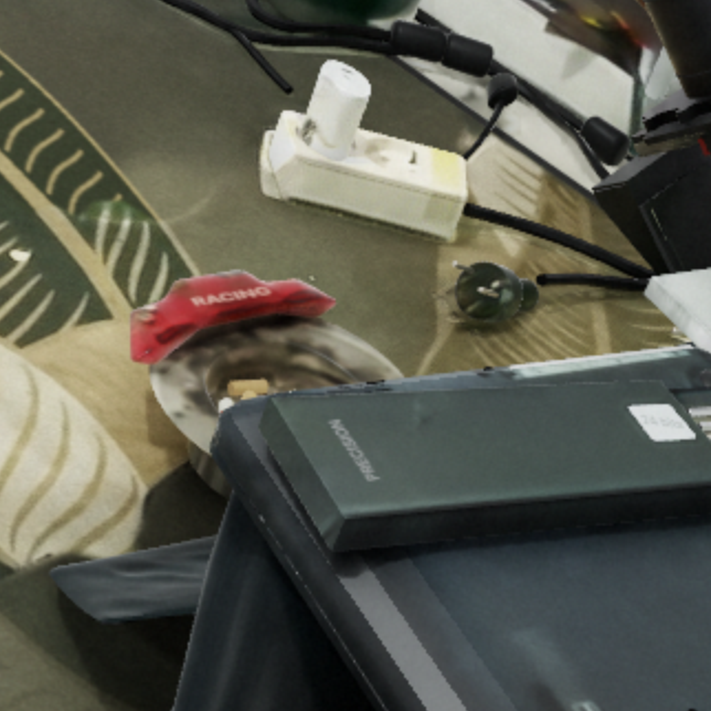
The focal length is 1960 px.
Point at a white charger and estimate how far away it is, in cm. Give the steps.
Location: (336, 100)
Edge pixels: (321, 154), (350, 66)
Span in the image = √((350 - 321)² + (154 - 66)²) = 93 px
Real span ≈ 5.4 cm
Depth = focal length · real span / span in the image = 1960 · 5.4 / 93 = 113.8 cm
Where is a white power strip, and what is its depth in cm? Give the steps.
Location: (396, 197)
Edge pixels: (269, 152), (465, 202)
Span in the image = √((465 - 269)² + (202 - 152)²) = 202 px
Real span ≈ 12.5 cm
Depth = focal length · real span / span in the image = 1960 · 12.5 / 202 = 121.3 cm
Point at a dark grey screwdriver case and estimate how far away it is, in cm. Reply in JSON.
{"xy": [400, 484], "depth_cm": 62.4}
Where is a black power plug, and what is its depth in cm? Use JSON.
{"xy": [491, 292], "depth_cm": 109.8}
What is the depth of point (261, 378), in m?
1.013
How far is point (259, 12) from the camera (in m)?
1.359
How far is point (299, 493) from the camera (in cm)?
62.9
